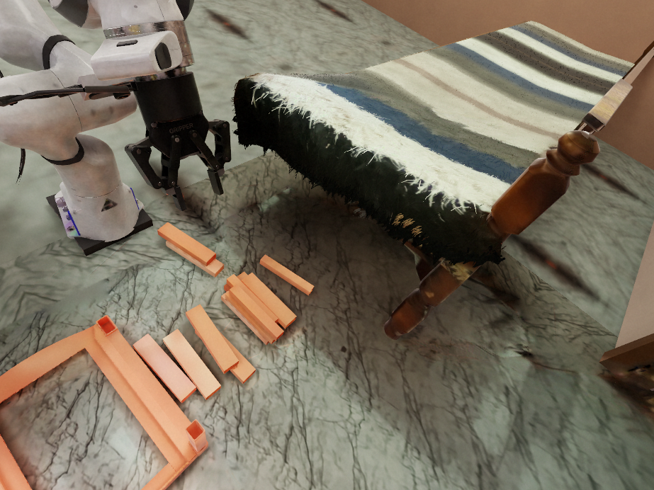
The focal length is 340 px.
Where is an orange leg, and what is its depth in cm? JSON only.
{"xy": [147, 346], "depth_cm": 71.0}
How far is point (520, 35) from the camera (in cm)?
139.5
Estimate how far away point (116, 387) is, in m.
0.651
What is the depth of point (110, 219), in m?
0.802
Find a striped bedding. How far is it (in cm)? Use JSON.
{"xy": [405, 171], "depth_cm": 60.4}
